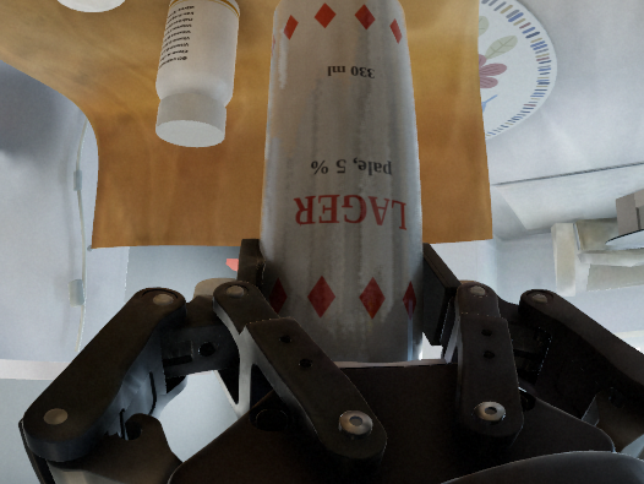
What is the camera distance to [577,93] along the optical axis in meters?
1.563

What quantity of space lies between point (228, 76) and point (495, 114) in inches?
68.73

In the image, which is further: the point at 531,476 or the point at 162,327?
the point at 162,327

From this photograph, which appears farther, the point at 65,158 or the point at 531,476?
the point at 65,158

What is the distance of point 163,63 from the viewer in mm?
234

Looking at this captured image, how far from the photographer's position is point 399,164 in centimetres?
14.6

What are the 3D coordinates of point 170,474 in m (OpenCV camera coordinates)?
(-0.024, 0.041, 0.072)

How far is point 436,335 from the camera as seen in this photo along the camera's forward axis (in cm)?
14.5

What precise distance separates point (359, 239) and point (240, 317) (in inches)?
1.70

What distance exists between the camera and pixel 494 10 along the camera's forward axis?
1.095 meters

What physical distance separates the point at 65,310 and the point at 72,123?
0.333 metres

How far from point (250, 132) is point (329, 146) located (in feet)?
0.807

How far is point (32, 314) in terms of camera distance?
66.4 centimetres

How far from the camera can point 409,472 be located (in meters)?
0.073

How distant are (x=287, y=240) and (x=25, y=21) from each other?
25.3cm

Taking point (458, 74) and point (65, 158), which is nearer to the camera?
point (458, 74)

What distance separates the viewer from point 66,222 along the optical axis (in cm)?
72.8

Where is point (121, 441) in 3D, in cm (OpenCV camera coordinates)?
(-3.5, 3.7, 7.6)

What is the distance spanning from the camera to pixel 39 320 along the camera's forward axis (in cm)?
67.5

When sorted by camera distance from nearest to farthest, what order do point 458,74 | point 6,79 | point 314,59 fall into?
point 314,59 → point 458,74 → point 6,79

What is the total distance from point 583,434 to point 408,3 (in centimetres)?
24.4

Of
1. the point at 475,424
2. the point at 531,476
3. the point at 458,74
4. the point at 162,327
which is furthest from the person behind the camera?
the point at 458,74

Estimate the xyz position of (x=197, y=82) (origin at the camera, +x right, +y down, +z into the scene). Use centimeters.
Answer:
(-6.4, -8.2, 23.0)
